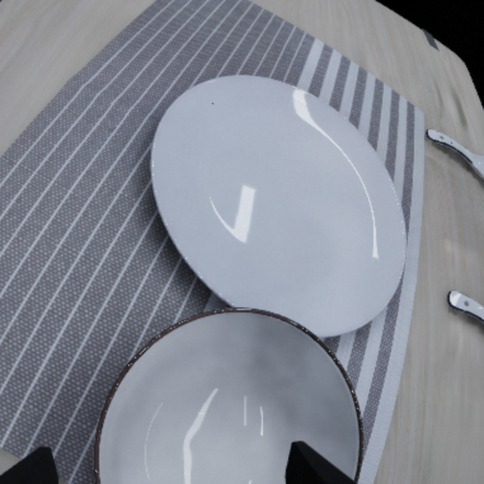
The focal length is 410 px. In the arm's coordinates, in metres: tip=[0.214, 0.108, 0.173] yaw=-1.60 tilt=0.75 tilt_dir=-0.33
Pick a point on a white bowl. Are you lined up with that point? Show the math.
White bowl: pixel (233, 386)
Going straight down, the gripper lands at: (124, 444)
Error right in the picture ≈ 0.057 m
Error up in the picture ≈ 0.030 m
Picture right, in the arm's axes = (cos(yaw), sin(yaw)) = (cos(-1.60), sin(-1.60)) = (-0.029, -1.000)
Picture up, in the arm's axes = (-sin(yaw), cos(yaw)) = (1.000, -0.029)
Move = error right * picture right + error up * picture up = 0.057 * (-0.029, -1.000) + 0.030 * (1.000, -0.029) = (0.028, -0.058) m
New position = tip + move = (0.214, 0.108) + (0.028, -0.058) = (0.242, 0.050) m
Length of the move = sqrt(0.028^2 + (-0.058)^2) = 0.064 m
Lined up (within 0.02 m)? 0.064 >= 0.02, so no
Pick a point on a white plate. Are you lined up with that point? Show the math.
White plate: pixel (249, 184)
Going straight down, the gripper lands at: (124, 444)
Error right in the picture ≈ 0.076 m
Error up in the picture ≈ 0.158 m
Picture right, in the arm's axes = (cos(yaw), sin(yaw)) = (cos(-1.60), sin(-1.60)) = (-0.029, -1.000)
Picture up, in the arm's axes = (-sin(yaw), cos(yaw)) = (1.000, -0.029)
Move = error right * picture right + error up * picture up = 0.076 * (-0.029, -1.000) + 0.158 * (1.000, -0.029) = (0.156, -0.081) m
New position = tip + move = (0.214, 0.108) + (0.156, -0.081) = (0.370, 0.027) m
Length of the move = sqrt(0.156^2 + (-0.081)^2) = 0.176 m
Lined up (within 0.02 m)? 0.176 >= 0.02, so no
